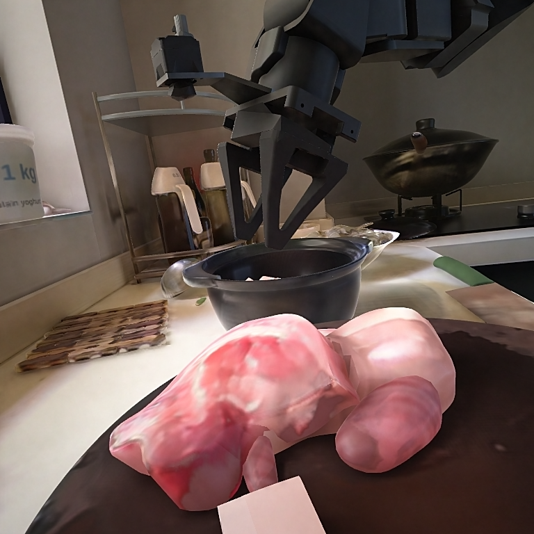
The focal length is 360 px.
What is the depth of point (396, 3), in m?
0.279
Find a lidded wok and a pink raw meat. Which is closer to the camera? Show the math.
Lidded wok: pixel (443, 170), depth: about 88.0 cm
Pink raw meat: pixel (264, 384), depth: about 17.3 cm
Depths: 17.3 < 88.0
Closer: pink raw meat
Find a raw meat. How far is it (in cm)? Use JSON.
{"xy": [391, 390], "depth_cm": 16.7}
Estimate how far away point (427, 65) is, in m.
0.407
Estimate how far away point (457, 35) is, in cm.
37.6
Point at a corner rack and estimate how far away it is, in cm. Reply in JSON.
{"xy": [163, 118], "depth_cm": 67.4}
